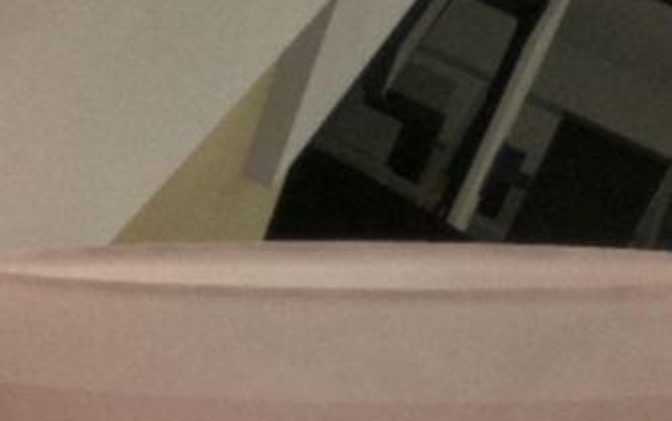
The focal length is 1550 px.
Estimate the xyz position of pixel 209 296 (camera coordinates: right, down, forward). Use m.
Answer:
(-0.010, 0.006, 0.117)

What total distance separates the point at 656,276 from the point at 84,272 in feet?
0.17

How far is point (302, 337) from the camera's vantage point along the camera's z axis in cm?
11.2

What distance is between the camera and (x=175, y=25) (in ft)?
1.64

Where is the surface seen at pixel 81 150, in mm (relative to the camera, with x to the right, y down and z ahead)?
(-77, -18, 466)

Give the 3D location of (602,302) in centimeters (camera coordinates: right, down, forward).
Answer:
(2.0, 0.7, 11.9)

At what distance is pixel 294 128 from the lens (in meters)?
1.04

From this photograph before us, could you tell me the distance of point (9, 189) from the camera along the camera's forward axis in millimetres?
418

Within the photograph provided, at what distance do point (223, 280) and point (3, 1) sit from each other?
0.23 meters

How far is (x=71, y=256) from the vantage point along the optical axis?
0.17 meters

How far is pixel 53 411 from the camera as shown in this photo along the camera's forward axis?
0.11 m

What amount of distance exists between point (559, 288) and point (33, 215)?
0.35m

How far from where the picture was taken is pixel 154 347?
113mm

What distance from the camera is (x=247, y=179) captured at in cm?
110.7

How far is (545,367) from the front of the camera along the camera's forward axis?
11.1 cm

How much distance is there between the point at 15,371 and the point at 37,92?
0.966ft

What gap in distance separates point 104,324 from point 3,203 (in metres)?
0.31

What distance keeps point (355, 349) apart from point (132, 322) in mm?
17
